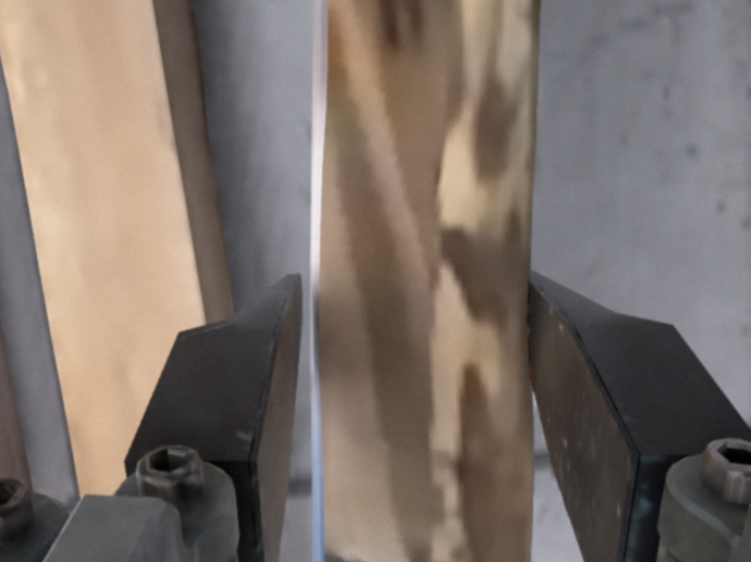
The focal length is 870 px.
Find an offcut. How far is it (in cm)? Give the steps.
Location: (447, 397)
Edge pixels: (310, 308), (528, 310)
Apparent size = sqrt((528 - 310)^2 + (310 - 308)^2) = 218 px
Actual size ≈ 3.1 cm
Depth = focal length * actual size / apparent size = 870 * 3.1 / 218 = 12.4 cm
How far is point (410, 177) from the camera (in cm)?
11.7
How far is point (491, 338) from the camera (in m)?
0.12
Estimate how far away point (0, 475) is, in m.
0.19
